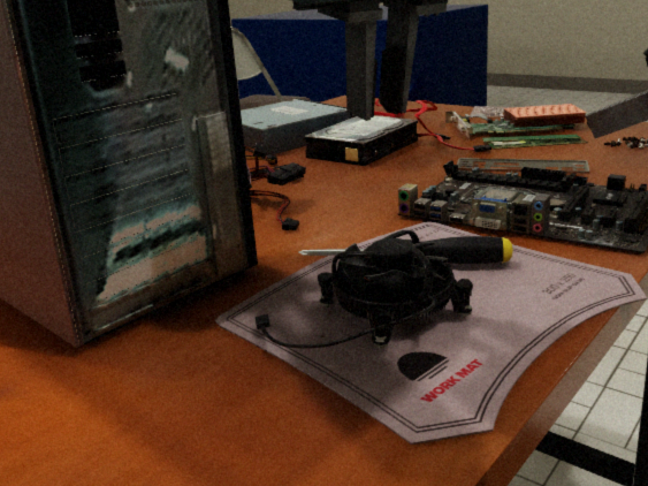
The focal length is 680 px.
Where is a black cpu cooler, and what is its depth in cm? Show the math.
Location: (397, 275)
Edges: (321, 286), (452, 271)
Span in the image = √((452 − 321)² + (286 − 271)²) = 132 px
Physical span ≈ 10.1 cm
Depth = focal length × physical span ÷ span in the image = 680 × 10.1 ÷ 132 = 52.0 cm
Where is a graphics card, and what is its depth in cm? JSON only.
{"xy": [559, 113], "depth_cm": 101.2}
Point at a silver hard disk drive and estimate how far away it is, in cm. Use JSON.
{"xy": [343, 137], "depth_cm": 92.2}
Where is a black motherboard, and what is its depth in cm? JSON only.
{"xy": [637, 217], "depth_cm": 63.2}
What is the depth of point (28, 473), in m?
0.379
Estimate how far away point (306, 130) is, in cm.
101.9
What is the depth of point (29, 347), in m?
0.511
